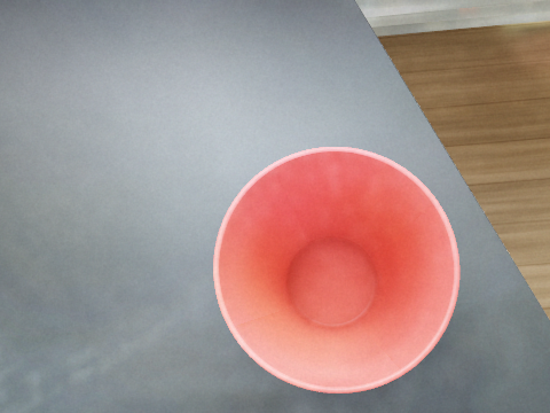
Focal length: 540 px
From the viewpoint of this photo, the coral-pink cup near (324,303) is 269 millimeters away.
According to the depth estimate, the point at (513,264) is 268 millimeters from the camera.
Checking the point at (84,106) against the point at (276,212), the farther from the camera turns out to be the point at (84,106).
